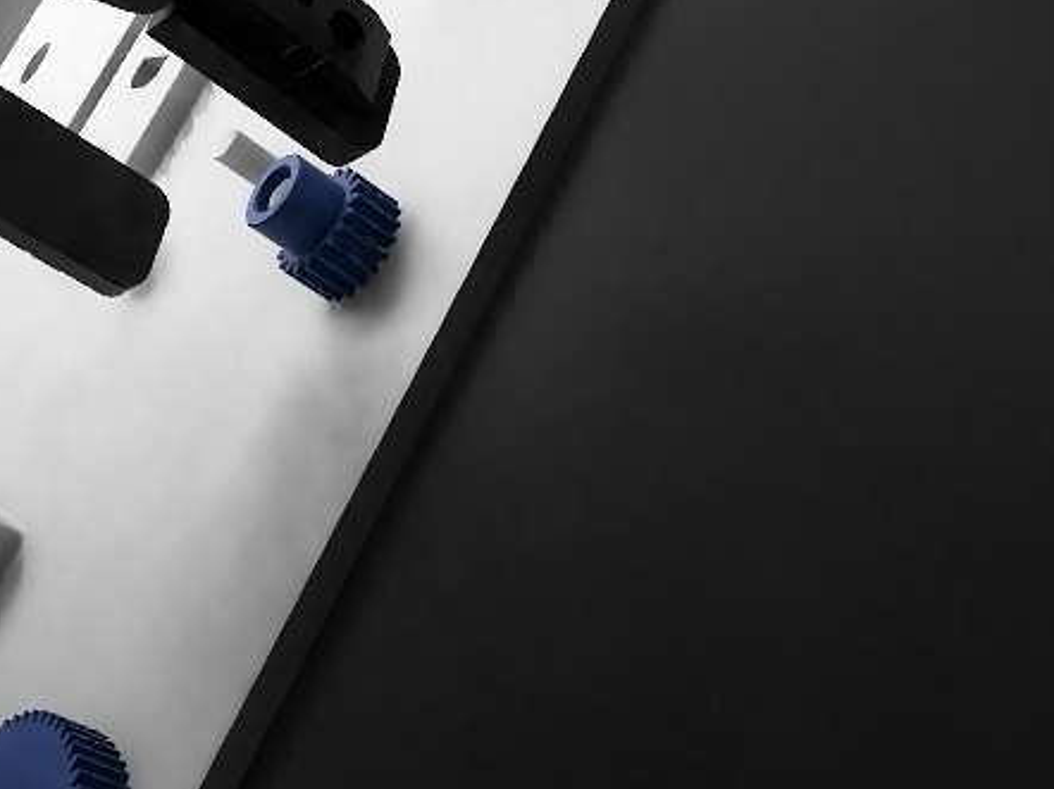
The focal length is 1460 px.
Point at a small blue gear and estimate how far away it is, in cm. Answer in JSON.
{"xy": [323, 239], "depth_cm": 25.8}
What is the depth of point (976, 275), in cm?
16.9
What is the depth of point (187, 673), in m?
0.238
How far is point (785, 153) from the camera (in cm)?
20.5
